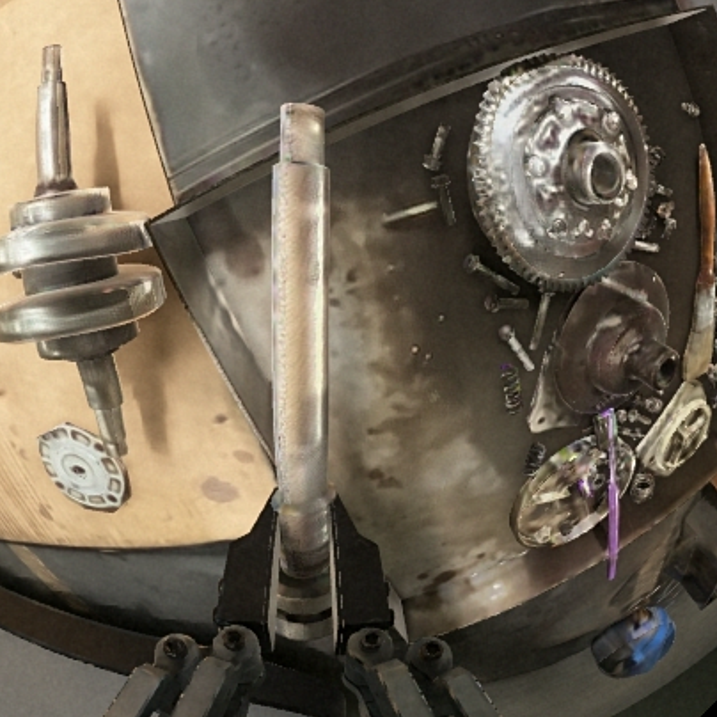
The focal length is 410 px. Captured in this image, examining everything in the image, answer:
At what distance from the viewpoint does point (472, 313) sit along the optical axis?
0.226m

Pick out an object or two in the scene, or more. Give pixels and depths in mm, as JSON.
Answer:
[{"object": "large metal gear", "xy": [538, 153], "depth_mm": 154}, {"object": "steel crankshaft", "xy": [59, 299], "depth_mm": 121}, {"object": "round metal cover", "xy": [533, 522], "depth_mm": 306}, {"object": "dark flanged metal disc", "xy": [606, 320], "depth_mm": 220}, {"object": "metal rod", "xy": [304, 235], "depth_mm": 94}]

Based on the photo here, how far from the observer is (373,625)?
0.279 feet

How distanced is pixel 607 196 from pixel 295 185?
0.481 feet

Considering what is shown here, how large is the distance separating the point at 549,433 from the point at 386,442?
12.1 cm

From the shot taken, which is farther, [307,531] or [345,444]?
[345,444]

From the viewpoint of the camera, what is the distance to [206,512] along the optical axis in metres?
0.267

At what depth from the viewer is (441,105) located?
0.581 ft

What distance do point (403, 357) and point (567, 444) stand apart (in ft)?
0.513

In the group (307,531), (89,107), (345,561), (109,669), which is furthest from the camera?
(109,669)

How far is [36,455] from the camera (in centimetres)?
24.1

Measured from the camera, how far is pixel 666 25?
15.9cm

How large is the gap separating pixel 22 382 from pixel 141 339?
11.2 centimetres

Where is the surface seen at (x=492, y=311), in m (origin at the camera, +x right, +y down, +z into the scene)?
(0.076, -0.024, 0.221)

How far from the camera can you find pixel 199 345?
8.47 inches

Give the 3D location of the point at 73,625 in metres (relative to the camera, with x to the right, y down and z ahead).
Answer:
(-0.251, 0.277, 0.266)

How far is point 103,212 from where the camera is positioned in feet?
0.465

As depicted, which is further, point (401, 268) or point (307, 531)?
point (401, 268)
